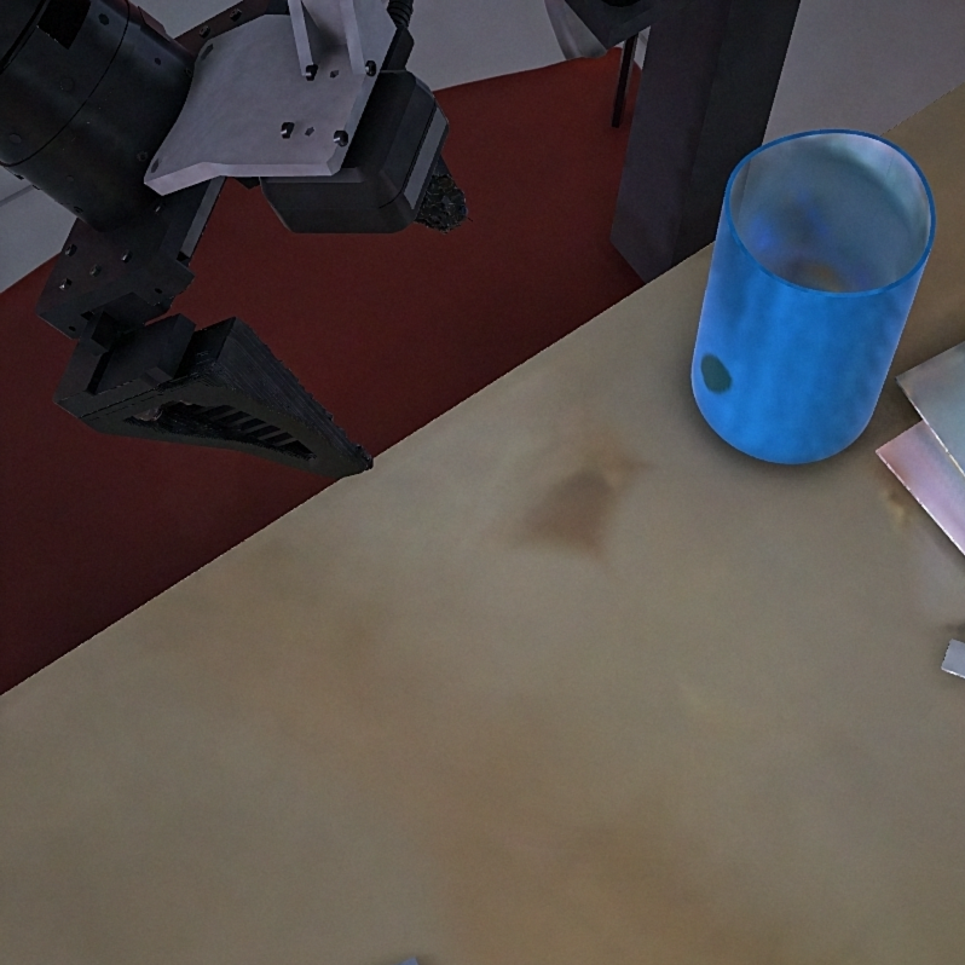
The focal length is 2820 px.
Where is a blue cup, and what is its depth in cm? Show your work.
Location: (785, 342)
Opposite edges: (708, 274), (908, 316)
Apparent size = sqrt((908 - 708)^2 + (316 - 274)^2) = 204 px
Physical size ≈ 6.6 cm
Distance from the camera = focal length * physical size / apparent size = 2820 * 6.6 / 204 = 91.2 cm
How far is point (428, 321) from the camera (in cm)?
134.8
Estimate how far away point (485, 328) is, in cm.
135.0
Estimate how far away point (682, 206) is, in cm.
126.8
